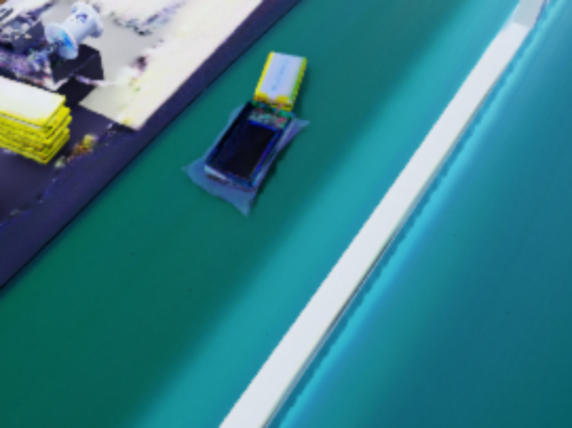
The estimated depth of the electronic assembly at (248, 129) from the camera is forty-two inches.
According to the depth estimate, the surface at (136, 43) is forty-six inches from the camera.
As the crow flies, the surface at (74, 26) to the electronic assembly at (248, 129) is eleven inches.
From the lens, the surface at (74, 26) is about forty inches away.
